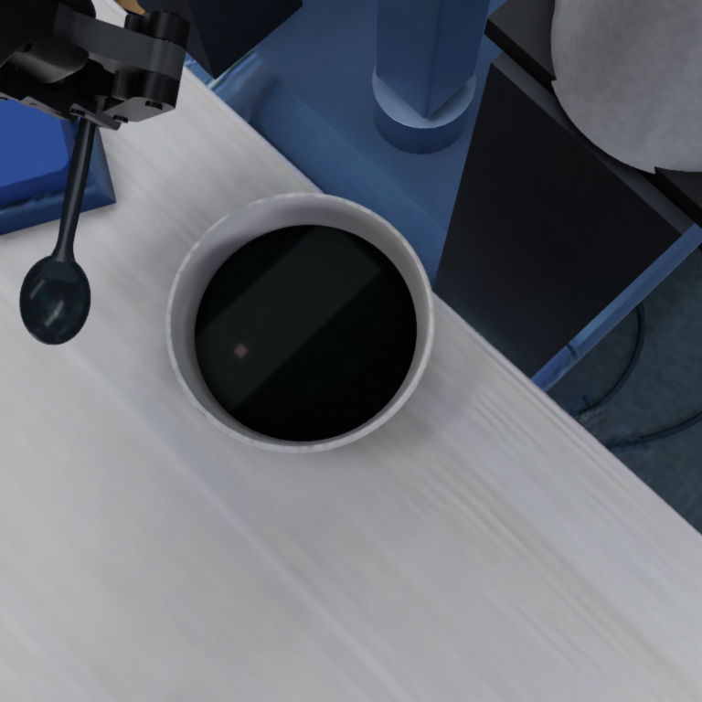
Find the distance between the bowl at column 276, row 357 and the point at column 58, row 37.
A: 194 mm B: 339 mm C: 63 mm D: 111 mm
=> A
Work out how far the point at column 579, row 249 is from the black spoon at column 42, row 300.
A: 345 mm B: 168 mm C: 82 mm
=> A
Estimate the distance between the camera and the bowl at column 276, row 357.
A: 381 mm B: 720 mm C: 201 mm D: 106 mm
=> A
